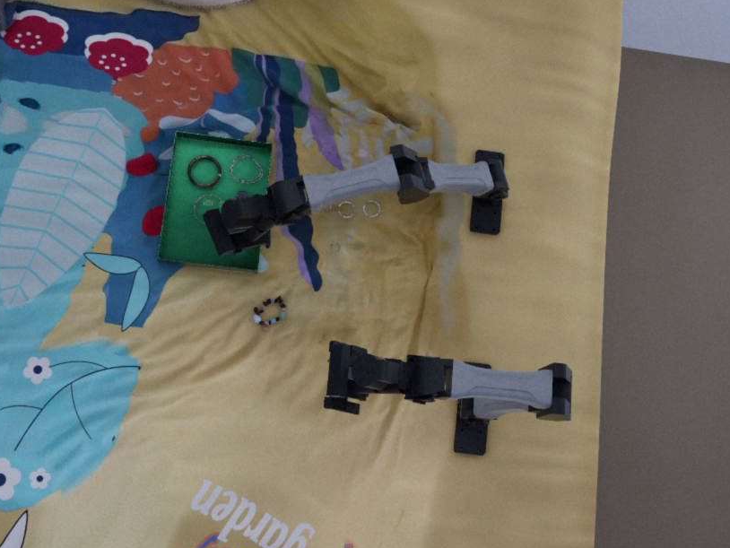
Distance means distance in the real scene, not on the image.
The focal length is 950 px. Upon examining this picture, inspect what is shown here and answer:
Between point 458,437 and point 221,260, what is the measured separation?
25.39 inches

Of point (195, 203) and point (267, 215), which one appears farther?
point (195, 203)

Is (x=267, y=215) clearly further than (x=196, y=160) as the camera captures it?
No

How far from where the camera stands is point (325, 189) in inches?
71.75

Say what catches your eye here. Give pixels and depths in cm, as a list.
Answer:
- green open box [178,235]: 209.5 cm

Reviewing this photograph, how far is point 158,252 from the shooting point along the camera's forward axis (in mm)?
2048

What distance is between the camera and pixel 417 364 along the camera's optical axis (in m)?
1.662

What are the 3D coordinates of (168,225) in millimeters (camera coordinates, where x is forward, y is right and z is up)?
(2096, -433, 106)

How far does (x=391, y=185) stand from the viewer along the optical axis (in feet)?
6.008

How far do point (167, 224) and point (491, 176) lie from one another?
0.719 m

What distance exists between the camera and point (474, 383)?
1652mm

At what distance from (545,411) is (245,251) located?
77.5cm

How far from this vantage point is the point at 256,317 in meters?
2.066

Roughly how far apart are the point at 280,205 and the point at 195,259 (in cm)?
35.3

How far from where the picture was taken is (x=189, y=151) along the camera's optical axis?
214.1 centimetres

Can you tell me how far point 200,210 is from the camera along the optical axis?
211.4 cm

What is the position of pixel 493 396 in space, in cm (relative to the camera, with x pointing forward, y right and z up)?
(166.7, 22.5, -21.5)

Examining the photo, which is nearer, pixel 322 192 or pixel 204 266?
pixel 322 192
